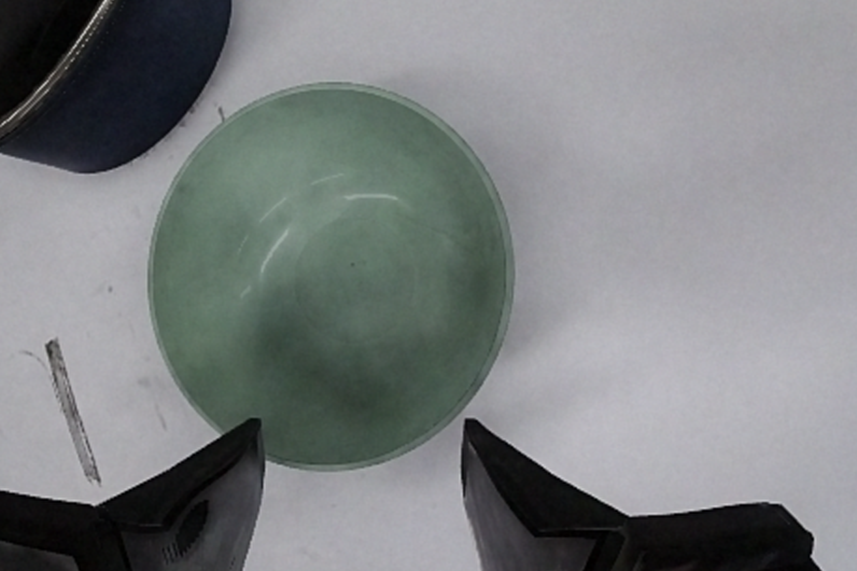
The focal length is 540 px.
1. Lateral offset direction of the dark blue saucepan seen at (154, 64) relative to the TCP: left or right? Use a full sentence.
Relative to my fingers, the dark blue saucepan seen at (154, 64) is on my left.
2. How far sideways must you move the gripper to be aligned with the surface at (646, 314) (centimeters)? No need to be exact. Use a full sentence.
To be in line with the surface at (646, 314), the fingertips should slide 11 cm to the right.
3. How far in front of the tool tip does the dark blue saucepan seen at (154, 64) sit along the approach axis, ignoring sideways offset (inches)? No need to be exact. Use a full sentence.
The remaining forward travel before the fingers are even with the dark blue saucepan seen at (154, 64) is 5 in.
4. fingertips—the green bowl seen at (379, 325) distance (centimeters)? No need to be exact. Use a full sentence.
Distance from the claw tips to the green bowl seen at (379, 325) is estimated at 10 cm.
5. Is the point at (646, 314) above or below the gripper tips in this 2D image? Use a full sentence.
In the 2D image, the point at (646, 314) is above the gripper tips.
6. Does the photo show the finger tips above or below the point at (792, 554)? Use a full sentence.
In the photo, the finger tips are above the point at (792, 554).
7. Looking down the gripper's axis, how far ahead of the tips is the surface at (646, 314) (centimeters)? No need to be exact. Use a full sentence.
The approach-axis offset between the TCP and the surface at (646, 314) is 8 cm.
